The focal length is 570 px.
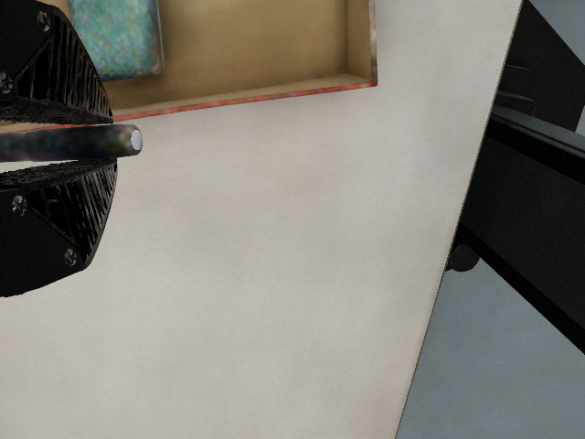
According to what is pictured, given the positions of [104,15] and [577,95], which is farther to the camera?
[577,95]

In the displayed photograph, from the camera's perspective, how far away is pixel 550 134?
0.562 meters

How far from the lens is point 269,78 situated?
34.8 cm

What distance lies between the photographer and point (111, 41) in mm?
297

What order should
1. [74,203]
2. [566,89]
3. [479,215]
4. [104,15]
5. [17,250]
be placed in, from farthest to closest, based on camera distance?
[566,89], [479,215], [104,15], [74,203], [17,250]

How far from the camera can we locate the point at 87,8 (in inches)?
11.39

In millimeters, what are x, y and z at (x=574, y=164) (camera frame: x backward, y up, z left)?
(-493, 48, -243)

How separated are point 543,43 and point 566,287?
50.2 cm

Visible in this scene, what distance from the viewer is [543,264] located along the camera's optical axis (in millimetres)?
515

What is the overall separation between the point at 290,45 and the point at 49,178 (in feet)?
0.759

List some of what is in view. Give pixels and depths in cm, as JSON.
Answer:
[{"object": "pen", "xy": [31, 142], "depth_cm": 18.8}]

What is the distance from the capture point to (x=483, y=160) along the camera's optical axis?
634mm

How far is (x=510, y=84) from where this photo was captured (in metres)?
0.829

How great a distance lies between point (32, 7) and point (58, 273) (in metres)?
0.064

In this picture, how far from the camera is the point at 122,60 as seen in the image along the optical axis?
11.86 inches

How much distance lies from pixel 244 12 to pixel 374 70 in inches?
3.61

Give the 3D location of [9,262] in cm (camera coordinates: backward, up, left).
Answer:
(-12.4, -0.9, 6.1)

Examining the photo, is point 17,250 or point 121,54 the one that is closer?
point 17,250
